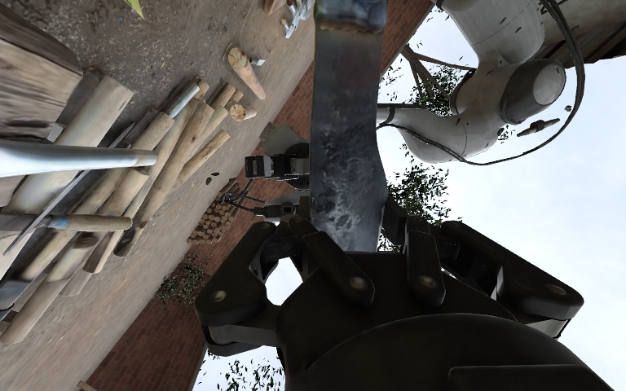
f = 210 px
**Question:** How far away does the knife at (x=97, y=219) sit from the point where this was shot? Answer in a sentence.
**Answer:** I'd say 431 millimetres.

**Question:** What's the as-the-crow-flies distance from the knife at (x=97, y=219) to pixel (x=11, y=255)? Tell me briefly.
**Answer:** About 112 millimetres.

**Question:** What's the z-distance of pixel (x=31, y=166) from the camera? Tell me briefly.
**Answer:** Roughly 180 millimetres.

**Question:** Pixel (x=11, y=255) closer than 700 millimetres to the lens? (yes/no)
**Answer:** Yes

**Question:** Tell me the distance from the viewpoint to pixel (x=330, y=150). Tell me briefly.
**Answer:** 138 millimetres from the camera.

